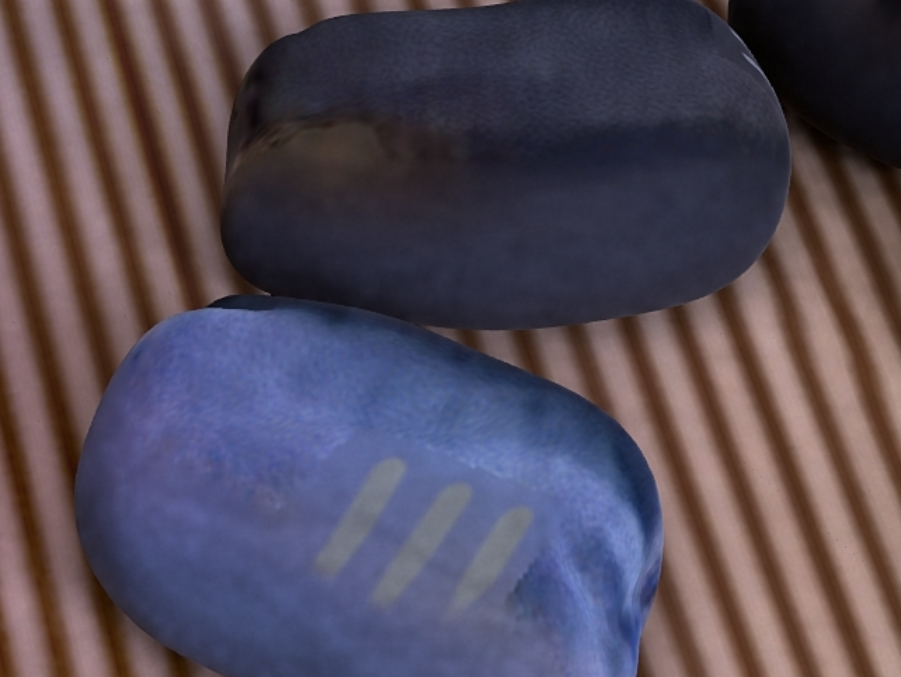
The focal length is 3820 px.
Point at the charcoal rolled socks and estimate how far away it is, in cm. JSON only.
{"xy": [355, 170], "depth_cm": 57.8}
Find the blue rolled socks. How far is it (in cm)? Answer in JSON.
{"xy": [379, 496], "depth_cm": 52.5}
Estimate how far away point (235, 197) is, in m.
0.58
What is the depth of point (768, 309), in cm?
60.5
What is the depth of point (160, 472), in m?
0.53
